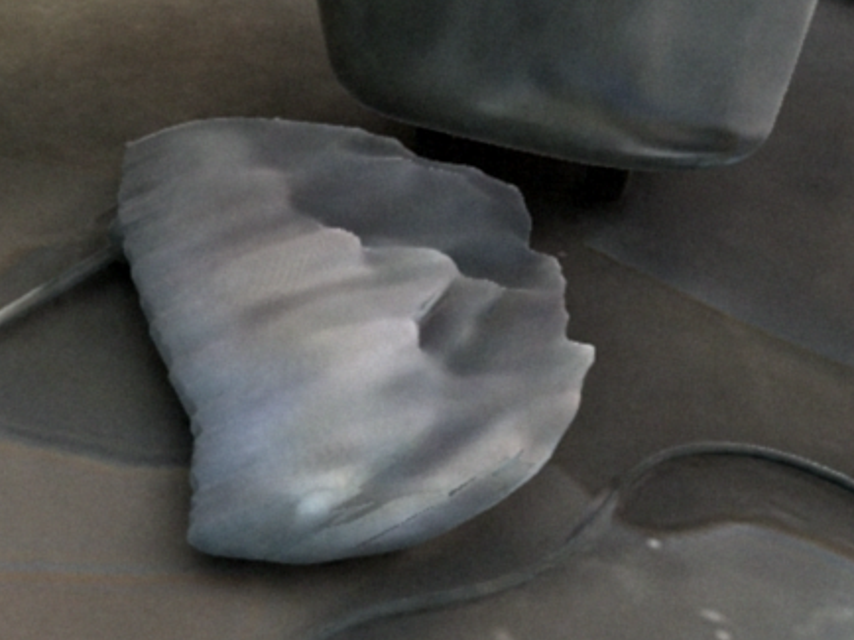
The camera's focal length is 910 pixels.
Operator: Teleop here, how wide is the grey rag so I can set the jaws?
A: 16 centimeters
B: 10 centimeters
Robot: B
